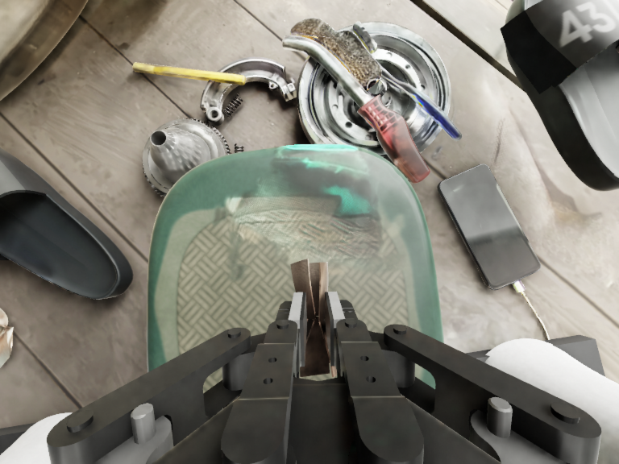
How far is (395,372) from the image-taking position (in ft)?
0.329

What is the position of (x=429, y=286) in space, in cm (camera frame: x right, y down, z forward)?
(9.9, 4.5, 22.3)

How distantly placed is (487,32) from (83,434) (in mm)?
539

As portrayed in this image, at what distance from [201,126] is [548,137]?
453 mm

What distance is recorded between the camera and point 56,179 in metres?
0.358

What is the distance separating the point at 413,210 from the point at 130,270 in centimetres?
33.6

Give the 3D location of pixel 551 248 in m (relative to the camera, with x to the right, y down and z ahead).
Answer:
(0.306, 0.021, 0.342)

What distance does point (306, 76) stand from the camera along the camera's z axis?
337 millimetres

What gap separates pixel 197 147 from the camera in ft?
1.045

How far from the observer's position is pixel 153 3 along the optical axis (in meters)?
0.384

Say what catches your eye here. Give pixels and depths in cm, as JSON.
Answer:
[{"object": "black phone", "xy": [477, 227], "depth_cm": 33.6}, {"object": "black slide sandal", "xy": [104, 273], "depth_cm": 32.1}, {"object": "yellow pencil", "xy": [216, 76], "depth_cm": 34.0}, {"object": "wire brush", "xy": [325, 40], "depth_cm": 31.9}, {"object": "grey brake shoe", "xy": [262, 71], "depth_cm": 35.5}]

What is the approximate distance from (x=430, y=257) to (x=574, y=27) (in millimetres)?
234

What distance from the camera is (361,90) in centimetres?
31.1

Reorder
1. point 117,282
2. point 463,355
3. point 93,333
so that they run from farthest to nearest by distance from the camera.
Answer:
point 93,333
point 117,282
point 463,355

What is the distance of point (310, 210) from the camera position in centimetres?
23.1

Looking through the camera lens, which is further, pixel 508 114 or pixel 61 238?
pixel 508 114

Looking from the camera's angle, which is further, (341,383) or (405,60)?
(405,60)

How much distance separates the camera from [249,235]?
0.229m
